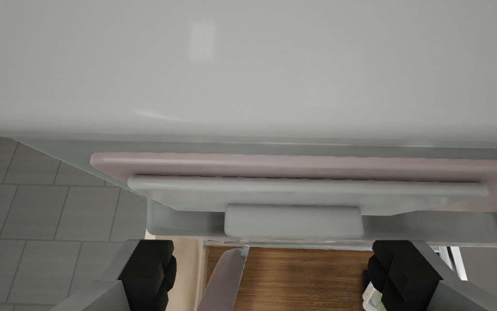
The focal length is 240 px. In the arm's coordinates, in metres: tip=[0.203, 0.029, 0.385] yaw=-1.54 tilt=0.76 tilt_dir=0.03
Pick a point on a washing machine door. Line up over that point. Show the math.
Washing machine door: pixel (226, 283)
Going straight down, the gripper lands at: (253, 245)
Offset right in the picture ≈ -0.027 m
Offset up in the picture ≈ -0.028 m
Picture right, in the arm's axes = (cos(yaw), sin(yaw)) = (cos(-1.54), sin(-1.54)) = (0.031, -1.000)
Picture up, in the arm's axes = (-sin(yaw), cos(yaw)) = (1.000, 0.031)
Move = offset right × picture right + offset up × picture up = -0.027 × (0.031, -1.000) + (-0.028) × (1.000, 0.031) = (-0.029, 0.026) m
Goal = tip + move = (0.203, 0.029) + (-0.029, 0.026) = (0.174, 0.055) m
Length of the move = √((-0.029)² + 0.026²) = 0.039 m
Already lined up (within 0.02 m)? 0.039 ≥ 0.02, so no
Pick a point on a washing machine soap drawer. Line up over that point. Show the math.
Washing machine soap drawer: pixel (330, 210)
Going straight down, the gripper lands at: (253, 245)
Offset right in the picture ≈ 0.020 m
Offset up in the picture ≈ 0.013 m
Picture right, in the arm's axes = (cos(yaw), sin(yaw)) = (cos(-1.54), sin(-1.54)) = (0.031, -1.000)
Picture up, in the arm's axes = (-sin(yaw), cos(yaw)) = (1.000, 0.031)
Move = offset right × picture right + offset up × picture up = 0.020 × (0.031, -1.000) + 0.013 × (1.000, 0.031) = (0.014, -0.020) m
Goal = tip + move = (0.203, 0.029) + (0.014, -0.020) = (0.217, 0.009) m
Length of the move = √(0.014² + (-0.020)²) = 0.024 m
Already lined up (within 0.02 m)? 0.024 ≥ 0.02, so no
